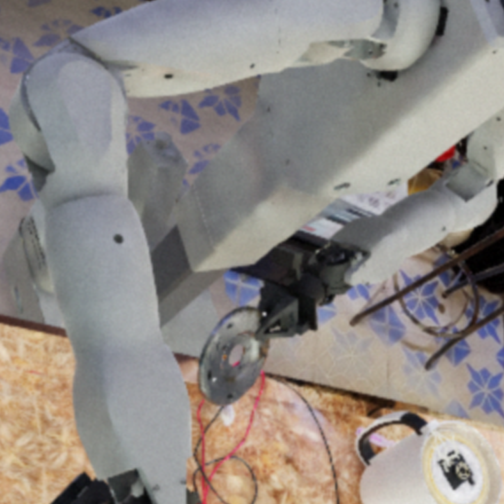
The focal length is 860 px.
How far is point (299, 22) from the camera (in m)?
1.042
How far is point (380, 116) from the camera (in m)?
1.264
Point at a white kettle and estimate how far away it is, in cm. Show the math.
Pixel: (458, 472)
Opposite edges: (362, 474), (497, 461)
Span in pixels = √((497 - 362)² + (474 - 461)²) = 136 px
Real span ≈ 22.7 cm
Depth = focal length × real span / span in pixels = 860 × 22.7 / 136 = 143.5 cm
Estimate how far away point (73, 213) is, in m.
0.856
